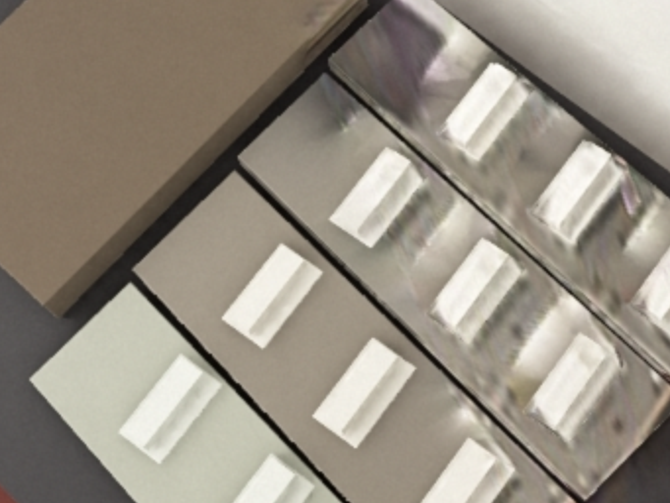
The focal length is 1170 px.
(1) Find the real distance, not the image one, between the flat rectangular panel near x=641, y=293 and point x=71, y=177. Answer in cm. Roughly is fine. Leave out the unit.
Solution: 37
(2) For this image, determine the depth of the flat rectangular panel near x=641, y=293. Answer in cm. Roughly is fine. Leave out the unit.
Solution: 71
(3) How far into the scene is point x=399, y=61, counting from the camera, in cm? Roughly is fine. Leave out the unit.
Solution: 79
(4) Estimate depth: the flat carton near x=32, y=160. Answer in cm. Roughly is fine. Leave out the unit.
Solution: 77
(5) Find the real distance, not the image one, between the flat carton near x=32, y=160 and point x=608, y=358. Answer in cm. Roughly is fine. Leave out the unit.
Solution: 39
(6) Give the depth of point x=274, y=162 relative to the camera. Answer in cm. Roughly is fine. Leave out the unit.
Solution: 77
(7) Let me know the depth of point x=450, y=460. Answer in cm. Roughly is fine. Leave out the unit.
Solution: 69
